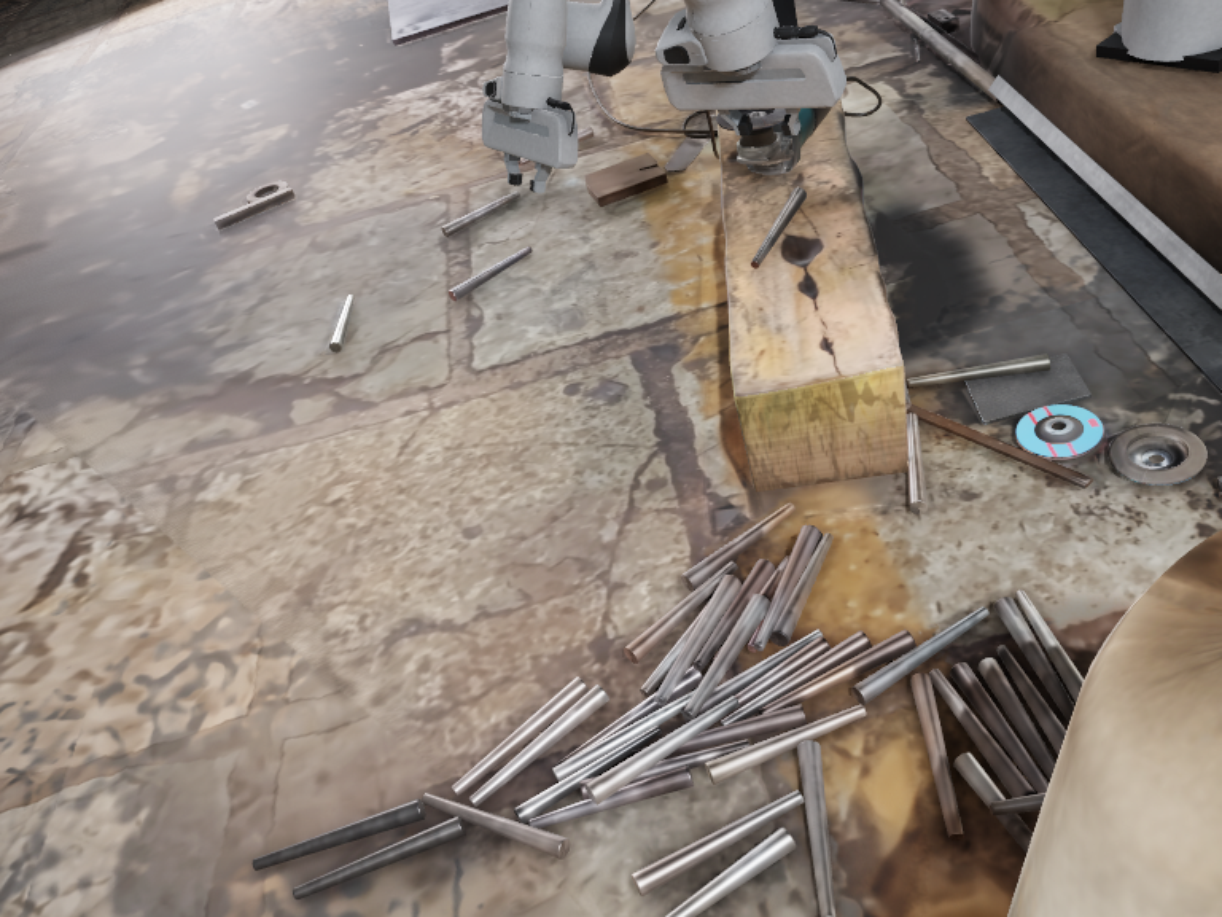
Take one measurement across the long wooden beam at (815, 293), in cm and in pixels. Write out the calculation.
Physical span ~ 17.2 cm
Edges: (728, 305), (884, 284)
Span in pixels = sqrt((884 - 728)**2 + (305 - 284)**2) = 157 px
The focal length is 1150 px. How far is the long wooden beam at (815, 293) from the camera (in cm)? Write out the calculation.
Depth = focal length * physical span / span in pixels = 1150 * 17.2 / 157 = 126.0 cm
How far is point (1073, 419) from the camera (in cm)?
119.7
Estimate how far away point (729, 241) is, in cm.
139.9
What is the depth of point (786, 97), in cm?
123.2
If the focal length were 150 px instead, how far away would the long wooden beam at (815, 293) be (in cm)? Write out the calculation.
Depth = focal length * physical span / span in pixels = 150 * 17.2 / 157 = 16.4 cm
